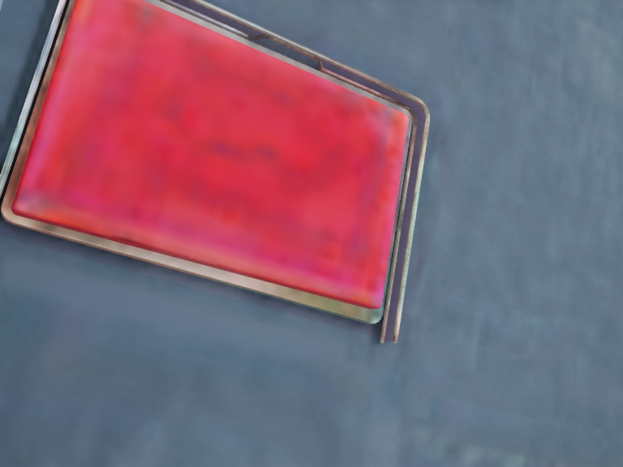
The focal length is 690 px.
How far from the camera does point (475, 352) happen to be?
0.255 m

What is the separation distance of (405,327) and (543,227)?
81mm

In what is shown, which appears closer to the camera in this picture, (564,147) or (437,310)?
(437,310)

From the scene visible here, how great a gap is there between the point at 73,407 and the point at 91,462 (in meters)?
0.016

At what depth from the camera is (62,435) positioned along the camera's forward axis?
18.4 cm

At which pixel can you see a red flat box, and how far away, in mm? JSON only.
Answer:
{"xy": [165, 109], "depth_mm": 201}

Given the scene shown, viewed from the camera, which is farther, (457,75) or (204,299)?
(457,75)

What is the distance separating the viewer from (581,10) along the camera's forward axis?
0.314 m

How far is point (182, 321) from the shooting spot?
0.204 metres

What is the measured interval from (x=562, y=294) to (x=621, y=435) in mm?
65

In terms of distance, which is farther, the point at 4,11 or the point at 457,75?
the point at 457,75

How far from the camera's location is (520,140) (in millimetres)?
283

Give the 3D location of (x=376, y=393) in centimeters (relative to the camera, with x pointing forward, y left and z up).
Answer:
(23.2, -2.2, -5.4)

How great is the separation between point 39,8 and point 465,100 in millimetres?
157

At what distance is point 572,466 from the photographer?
27.0 cm

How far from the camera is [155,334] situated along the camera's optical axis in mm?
199

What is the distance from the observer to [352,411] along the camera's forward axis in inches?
8.93

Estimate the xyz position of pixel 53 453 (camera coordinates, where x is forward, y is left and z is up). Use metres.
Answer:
(0.182, 0.068, -0.058)
